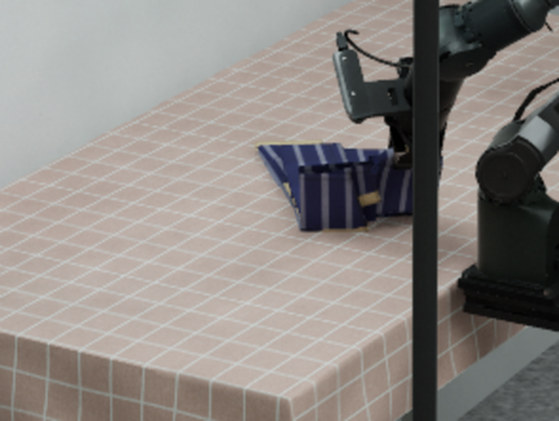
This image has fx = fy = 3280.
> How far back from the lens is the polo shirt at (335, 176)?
3.57 metres
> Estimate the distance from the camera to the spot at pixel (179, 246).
3.59 metres
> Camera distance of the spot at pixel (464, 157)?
3.85 metres
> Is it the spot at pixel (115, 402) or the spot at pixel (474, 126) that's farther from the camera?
The spot at pixel (474, 126)
